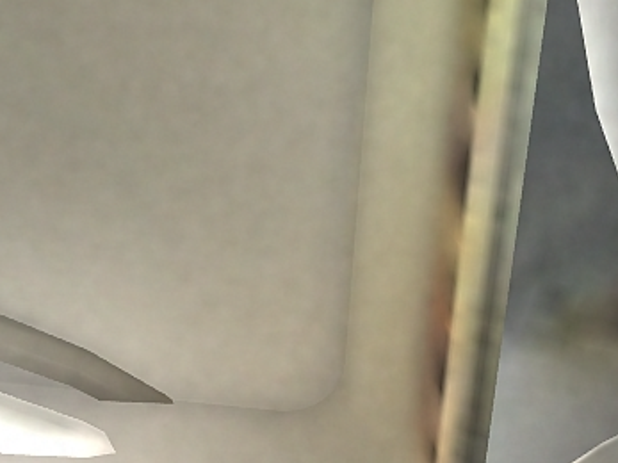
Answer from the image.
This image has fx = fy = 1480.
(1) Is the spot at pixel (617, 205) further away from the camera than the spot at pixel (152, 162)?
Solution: yes
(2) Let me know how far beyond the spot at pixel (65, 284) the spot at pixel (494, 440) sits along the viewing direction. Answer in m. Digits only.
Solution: 0.035
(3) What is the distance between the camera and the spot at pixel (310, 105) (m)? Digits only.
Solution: 0.088
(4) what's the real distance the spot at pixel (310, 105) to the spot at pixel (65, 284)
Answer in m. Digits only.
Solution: 0.020
